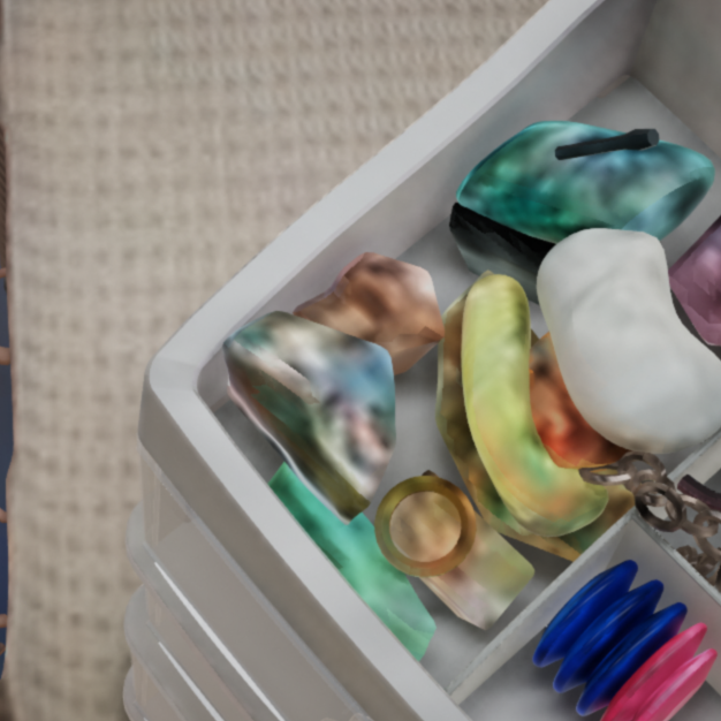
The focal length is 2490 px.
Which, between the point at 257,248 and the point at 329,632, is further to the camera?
the point at 257,248

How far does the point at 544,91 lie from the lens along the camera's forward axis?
53.3 cm

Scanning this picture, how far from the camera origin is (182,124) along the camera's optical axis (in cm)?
76.9

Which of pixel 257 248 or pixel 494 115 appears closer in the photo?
pixel 494 115

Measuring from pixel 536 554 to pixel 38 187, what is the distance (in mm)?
288

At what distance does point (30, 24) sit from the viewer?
2.556 ft

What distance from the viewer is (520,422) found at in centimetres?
48.8

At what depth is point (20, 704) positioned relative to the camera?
2.262ft

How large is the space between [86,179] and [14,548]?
120 mm

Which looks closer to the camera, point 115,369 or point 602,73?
point 602,73

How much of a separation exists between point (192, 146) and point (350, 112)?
0.051 m

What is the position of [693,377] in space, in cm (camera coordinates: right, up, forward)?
(6.4, -0.3, 48.0)

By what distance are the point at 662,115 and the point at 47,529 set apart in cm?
23.8

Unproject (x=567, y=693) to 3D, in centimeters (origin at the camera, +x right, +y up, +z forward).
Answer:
(4.2, -6.8, 50.7)

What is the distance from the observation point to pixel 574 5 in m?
0.515

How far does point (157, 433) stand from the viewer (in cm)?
51.2

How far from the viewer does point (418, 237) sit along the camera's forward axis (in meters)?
0.545
